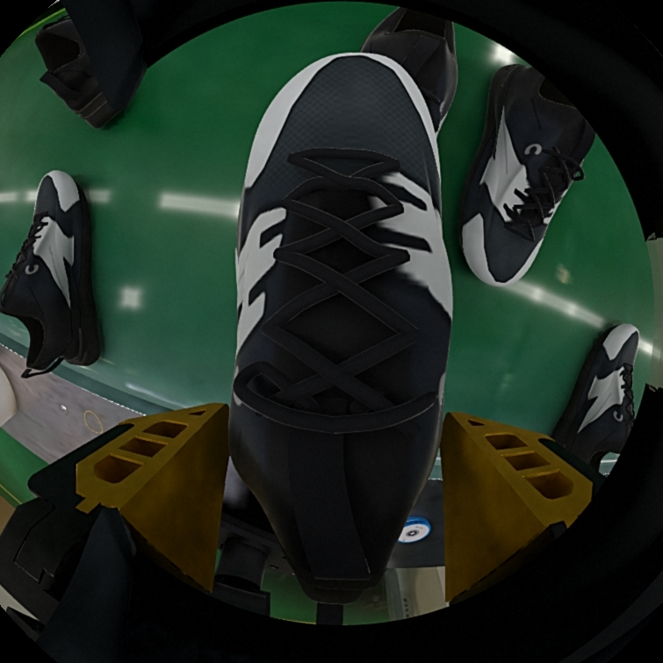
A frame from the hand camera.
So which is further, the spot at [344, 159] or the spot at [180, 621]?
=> The spot at [344, 159]
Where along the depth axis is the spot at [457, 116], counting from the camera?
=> Approximately 20.3 cm
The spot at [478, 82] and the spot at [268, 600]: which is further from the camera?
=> The spot at [268, 600]
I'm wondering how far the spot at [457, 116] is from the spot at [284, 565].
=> Approximately 57.9 cm
